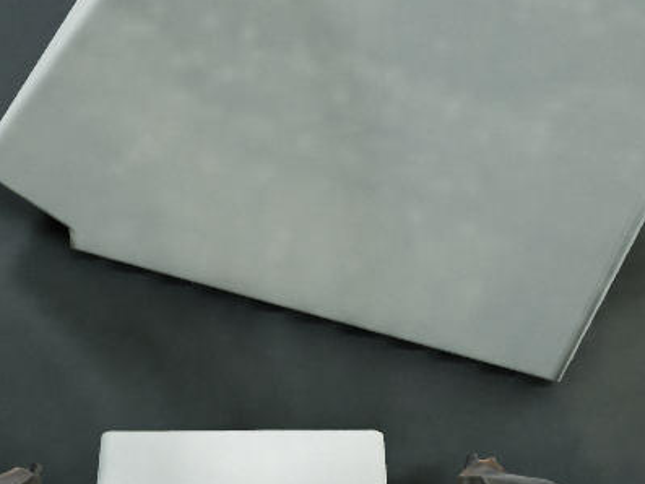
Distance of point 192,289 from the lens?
~19.0 cm
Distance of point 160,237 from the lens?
~17.8 cm
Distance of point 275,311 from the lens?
~18.8 cm
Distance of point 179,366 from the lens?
~18.1 cm
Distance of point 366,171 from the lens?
~14.8 cm
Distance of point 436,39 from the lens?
~12.5 cm
